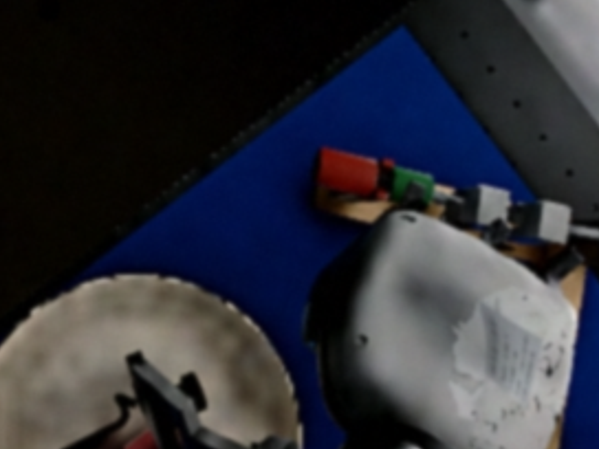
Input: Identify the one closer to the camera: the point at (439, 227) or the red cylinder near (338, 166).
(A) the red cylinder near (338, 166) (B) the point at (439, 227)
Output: (B)
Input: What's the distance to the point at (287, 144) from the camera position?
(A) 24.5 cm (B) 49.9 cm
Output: (B)
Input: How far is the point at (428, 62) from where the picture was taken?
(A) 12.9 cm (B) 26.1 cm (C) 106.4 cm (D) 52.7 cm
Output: (D)
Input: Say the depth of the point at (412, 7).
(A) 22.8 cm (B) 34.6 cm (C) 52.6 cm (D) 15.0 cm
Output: (C)
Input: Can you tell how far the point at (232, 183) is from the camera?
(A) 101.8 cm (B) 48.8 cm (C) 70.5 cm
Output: (B)
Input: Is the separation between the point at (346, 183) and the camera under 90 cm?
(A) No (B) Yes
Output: (B)
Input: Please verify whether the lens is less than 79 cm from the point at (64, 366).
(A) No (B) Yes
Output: (B)
